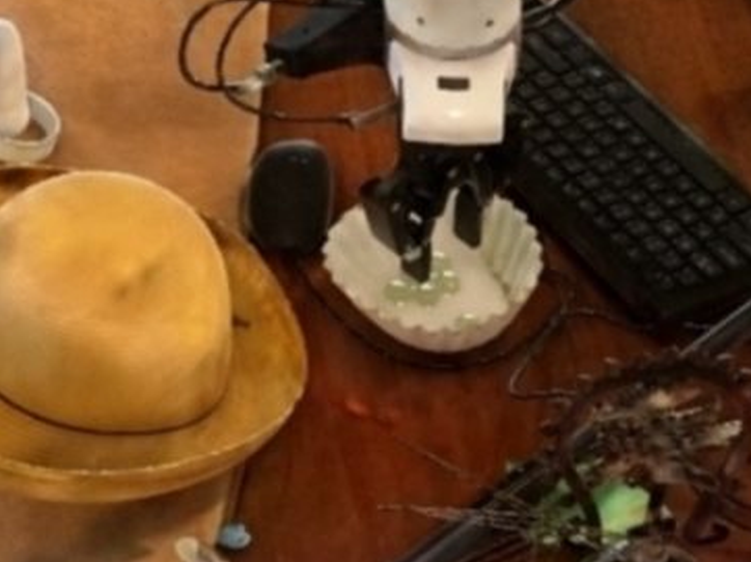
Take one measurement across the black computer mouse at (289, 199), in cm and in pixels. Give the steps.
Actual span ≈ 6.0 cm
Opposite edges: (247, 199), (331, 199)
Apparent span = 331 − 247 = 84 px
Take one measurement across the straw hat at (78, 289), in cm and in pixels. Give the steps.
Actual span ≈ 22.5 cm
Opposite edges: (78, 170), (78, 501)
Apparent span = 501 − 170 = 331 px
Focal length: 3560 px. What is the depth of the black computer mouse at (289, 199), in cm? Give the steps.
Distance from the camera = focal length × actual span ÷ apparent span = 3560 × 6.0 ÷ 84 = 254.3 cm
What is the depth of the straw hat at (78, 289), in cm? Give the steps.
Distance from the camera = focal length × actual span ÷ apparent span = 3560 × 22.5 ÷ 331 = 242.0 cm
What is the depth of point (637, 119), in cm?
256.9
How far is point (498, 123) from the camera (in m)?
2.250
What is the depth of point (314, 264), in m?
2.496
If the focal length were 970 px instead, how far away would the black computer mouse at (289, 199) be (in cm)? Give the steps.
Distance from the camera = focal length × actual span ÷ apparent span = 970 × 6.0 ÷ 84 = 69.3 cm
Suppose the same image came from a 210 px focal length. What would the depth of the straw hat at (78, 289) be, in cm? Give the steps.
Distance from the camera = focal length × actual span ÷ apparent span = 210 × 22.5 ÷ 331 = 14.3 cm
